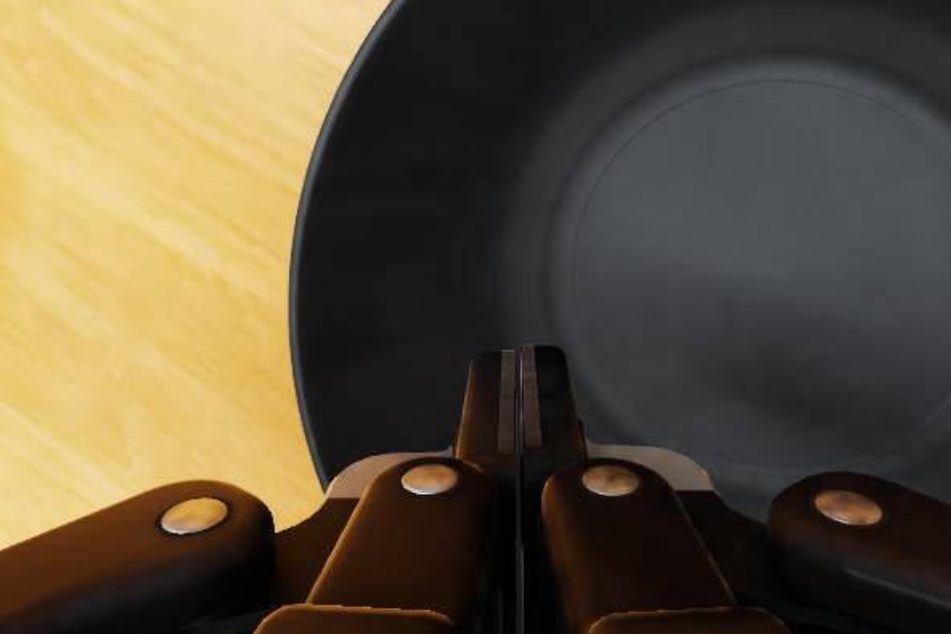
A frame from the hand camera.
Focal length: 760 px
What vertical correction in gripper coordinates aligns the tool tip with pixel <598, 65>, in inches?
Up 2.1 in.
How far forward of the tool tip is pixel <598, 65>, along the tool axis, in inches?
2.5 in.
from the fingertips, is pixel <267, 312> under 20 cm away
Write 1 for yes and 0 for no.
1
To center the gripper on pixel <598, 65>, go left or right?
Right.
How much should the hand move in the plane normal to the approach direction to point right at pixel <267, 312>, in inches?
Left 2.7 in, down 0.5 in.
